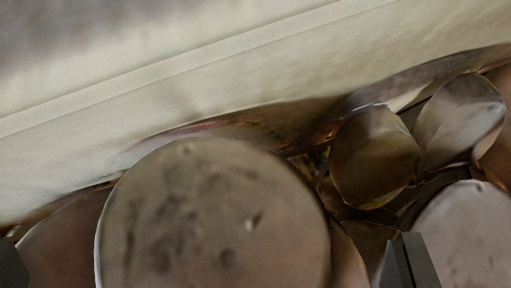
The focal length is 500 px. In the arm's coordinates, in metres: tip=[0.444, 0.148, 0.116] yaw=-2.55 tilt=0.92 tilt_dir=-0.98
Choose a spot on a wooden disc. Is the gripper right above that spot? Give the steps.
Wooden disc: at (374, 147)
Going straight down, the gripper lands at: (209, 255)
Gap right in the picture ≈ 0.053 m
Gap up in the picture ≈ 0.036 m
Picture right, in the arm's axes = (cos(yaw), sin(yaw)) = (cos(-2.55), sin(-2.55)) = (-0.830, -0.558)
Picture up, in the arm's axes = (-sin(yaw), cos(yaw)) = (0.558, -0.830)
Move = gap right × picture right + gap up × picture up = 0.053 × (-0.830, -0.558) + 0.036 × (0.558, -0.830) = (-0.024, -0.059) m
New position = tip + move = (0.444, 0.148) + (-0.024, -0.059) = (0.420, 0.089) m
Distance to move = √((-0.024)² + (-0.059)²) = 0.064 m
Lined up (within 0.02 m)? 0.064 ≥ 0.02, so no
